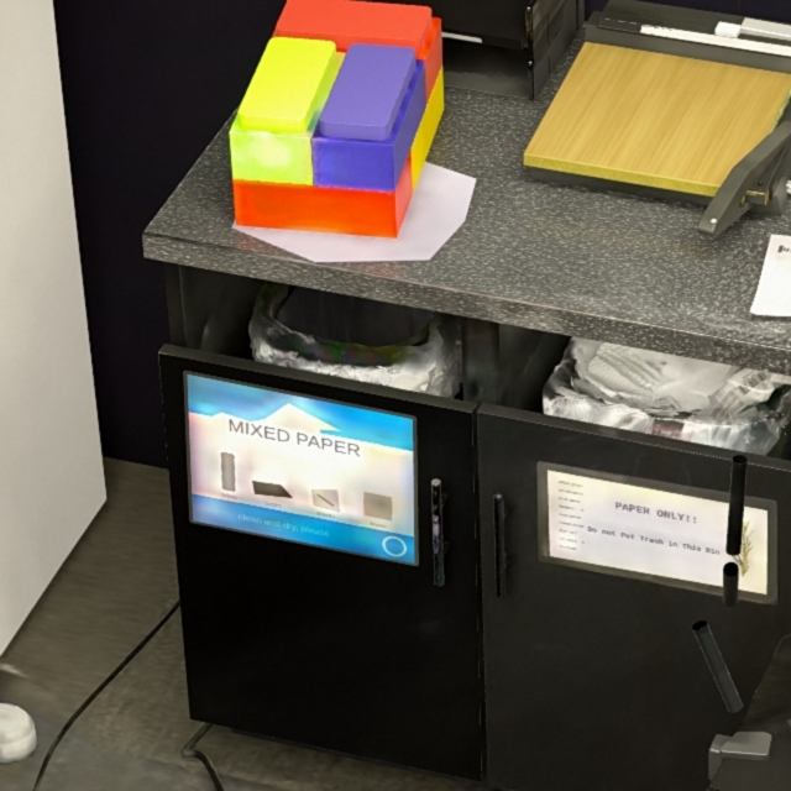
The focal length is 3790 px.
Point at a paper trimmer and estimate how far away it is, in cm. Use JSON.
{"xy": [750, 93], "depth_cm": 457.1}
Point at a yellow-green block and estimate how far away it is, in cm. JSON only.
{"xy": [266, 121], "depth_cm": 434.7}
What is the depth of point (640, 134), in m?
4.49
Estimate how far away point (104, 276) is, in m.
5.30
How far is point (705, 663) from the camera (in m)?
4.55
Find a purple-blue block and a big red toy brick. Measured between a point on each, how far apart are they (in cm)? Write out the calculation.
Purple-blue block: at (371, 120), depth: about 433.7 cm
Big red toy brick: at (304, 198), depth: about 439.2 cm
Offset across the image: about 11.9 cm
Depth offset = 439.2 - 433.7 = 5.5 cm
Total distance = sqrt(offset across the image^2 + depth offset^2) = sqrt(11.9^2 + 5.5^2) = 13.1 cm
